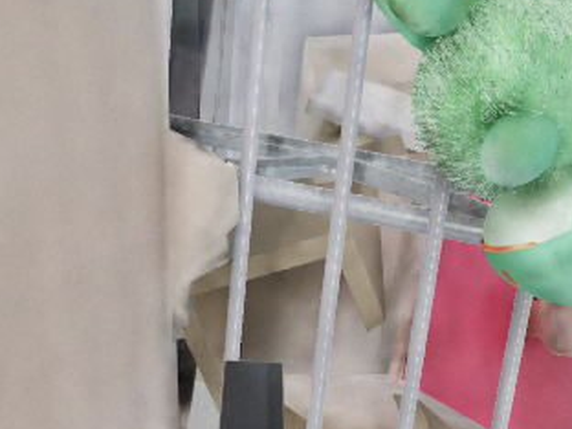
[INFO] closer to camera (the green toy near (x=527, y=123) vs the point at (x=46, y=244)): The green toy near (x=527, y=123)
[INFO] distance from the point at (x=46, y=244) to the green toy near (x=527, y=123): 93 mm
[INFO] closer: the point at (x=237, y=323) or the point at (x=55, y=186): The point at (x=55, y=186)
[INFO] which nearer the point at (x=528, y=413) or the point at (x=79, y=160): The point at (x=79, y=160)
